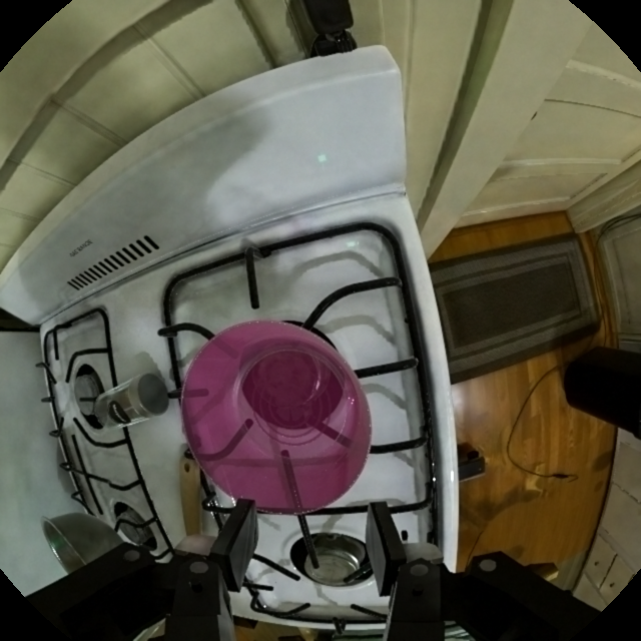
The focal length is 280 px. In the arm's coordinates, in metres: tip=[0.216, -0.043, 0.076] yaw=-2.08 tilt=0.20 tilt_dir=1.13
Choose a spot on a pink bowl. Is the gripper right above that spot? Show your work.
Pink bowl: at (240, 362)
Where the gripper would land: (340, 440)
Error right in the image ≈ -0.073 m
Error up in the image ≈ 0.053 m
Image right, in the arm's axes = (cos(yaw), sin(yaw)) = (cos(-2.08), sin(-2.08)) = (-0.487, -0.873)
Image up, in the arm's axes = (-sin(yaw), cos(yaw)) = (0.873, -0.487)
Move = error right × image right + error up × image up = -0.073 × (-0.487, -0.873) + 0.053 × (0.873, -0.487) = (0.082, 0.038) m
Target = tip + move = (0.216, -0.043) + (0.082, 0.038) = (0.298, -0.005) m
Distance to move = √(0.082² + 0.038²) = 0.090 m
Lined up (within 0.02 m)? 0.090 ≥ 0.02, so no
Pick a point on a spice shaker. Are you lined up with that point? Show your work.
Spice shaker: at (112, 416)
Where the gripper would land: (340, 440)
Error right in the image ≈ -0.226 m
Error up in the image ≈ -0.013 m (measured parallel to the ground, though from here the point appears above the landing spot)
Image right, in the arm's axes = (cos(yaw), sin(yaw)) = (cos(-2.08), sin(-2.08)) = (-0.487, -0.873)
Image up, in the arm's axes = (-sin(yaw), cos(yaw)) = (0.873, -0.487)
Move = error right × image right + error up × image up = -0.226 × (-0.487, -0.873) + (-0.013) × (0.873, -0.487) = (0.099, 0.204) m
Target = tip + move = (0.216, -0.043) + (0.099, 0.204) = (0.315, 0.161) m
Distance to move = √(0.099² + 0.204²) = 0.227 m
Lined up (within 0.02 m)? 0.227 ≥ 0.02, so no
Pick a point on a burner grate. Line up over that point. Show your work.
Burner grate: at (144, 489)
Where the gripper would land: (340, 440)
Error right in the image ≈ -0.247 m
Error up in the image ≈ -0.129 m
Image right, in the arm's axes = (cos(yaw), sin(yaw)) = (cos(-2.08), sin(-2.08)) = (-0.487, -0.873)
Image up, in the arm's axes = (-sin(yaw), cos(yaw)) = (0.873, -0.487)
Move = error right × image right + error up × image up = -0.247 × (-0.487, -0.873) + (-0.129) × (0.873, -0.487) = (0.008, 0.278) m
Target = tip + move = (0.216, -0.043) + (0.008, 0.278) = (0.224, 0.235) m
Distance to move = √(0.008² + 0.278²) = 0.278 m
Lined up to begin with (within 0.02 m)? 0.278 ≥ 0.02, so no
